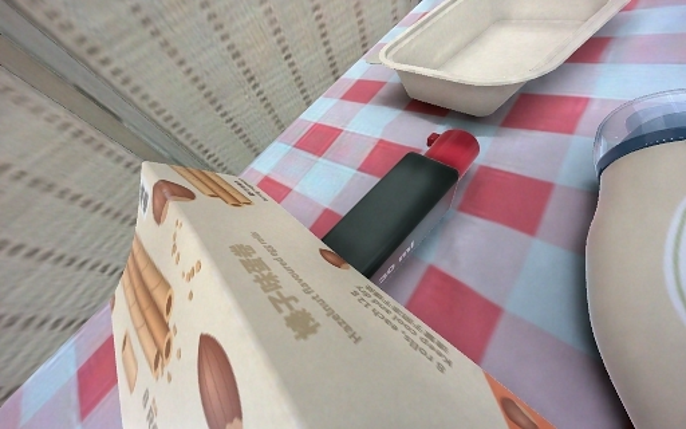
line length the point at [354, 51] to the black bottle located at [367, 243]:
40 cm.
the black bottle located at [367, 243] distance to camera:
9 cm.
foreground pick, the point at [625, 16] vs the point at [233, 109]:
The point at [625, 16].
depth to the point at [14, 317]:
21 cm.
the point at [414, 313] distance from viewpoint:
10 cm.
